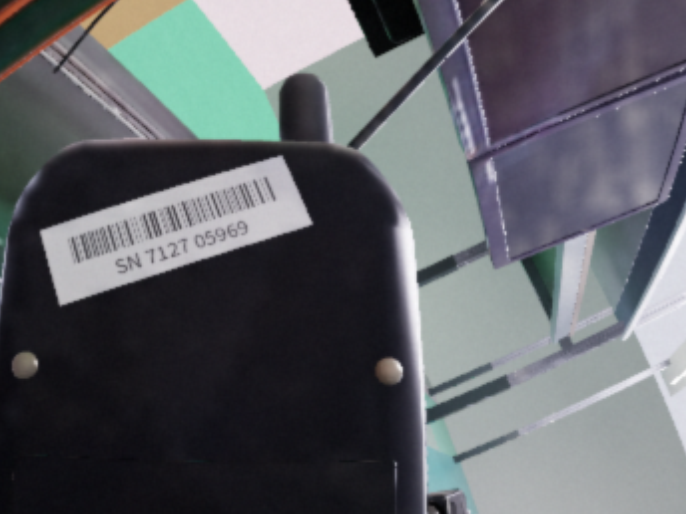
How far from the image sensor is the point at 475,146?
669 mm

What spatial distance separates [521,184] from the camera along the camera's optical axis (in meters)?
0.80

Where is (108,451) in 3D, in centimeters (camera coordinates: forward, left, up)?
(6.6, 2.5, -2.1)

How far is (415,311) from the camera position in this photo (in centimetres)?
8.1

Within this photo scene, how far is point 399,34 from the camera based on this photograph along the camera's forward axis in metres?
1.18

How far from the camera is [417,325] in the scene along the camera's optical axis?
3.19 inches

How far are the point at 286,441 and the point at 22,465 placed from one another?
1.17 inches

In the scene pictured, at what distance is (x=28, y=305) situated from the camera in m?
0.07

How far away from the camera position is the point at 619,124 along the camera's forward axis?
2.405 feet

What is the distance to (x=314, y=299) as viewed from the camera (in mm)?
77

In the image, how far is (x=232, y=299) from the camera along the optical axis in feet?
0.25

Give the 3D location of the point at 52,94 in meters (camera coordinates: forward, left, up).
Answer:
(0.867, 0.415, 0.247)

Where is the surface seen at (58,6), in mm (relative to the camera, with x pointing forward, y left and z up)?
(353, 167, 158)

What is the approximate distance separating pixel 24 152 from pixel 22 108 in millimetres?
84

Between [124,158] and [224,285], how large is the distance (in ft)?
0.07
